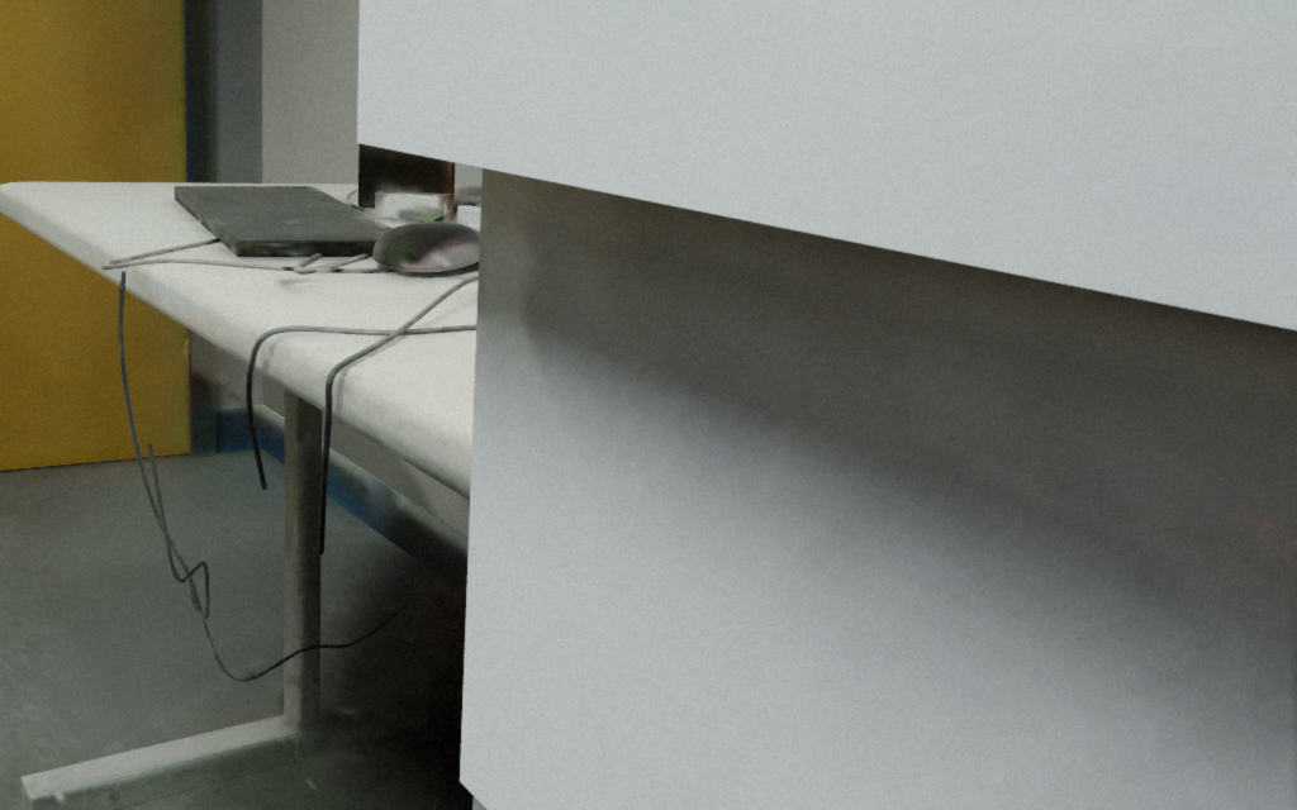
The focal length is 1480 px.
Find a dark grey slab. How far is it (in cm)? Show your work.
Pixel: (279, 230)
Opposite edges: (197, 221), (377, 221)
Apparent size = 377 - 197 = 180 px
Actual size: about 16.1 cm
Depth = focal length * actual size / apparent size = 1480 * 16.1 / 180 = 132.4 cm
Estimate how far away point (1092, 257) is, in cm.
12.5
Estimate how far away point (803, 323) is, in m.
0.193
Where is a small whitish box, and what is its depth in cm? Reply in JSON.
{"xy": [407, 206], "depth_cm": 148.2}
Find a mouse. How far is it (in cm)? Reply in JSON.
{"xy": [460, 244], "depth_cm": 114.3}
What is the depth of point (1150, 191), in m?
0.119
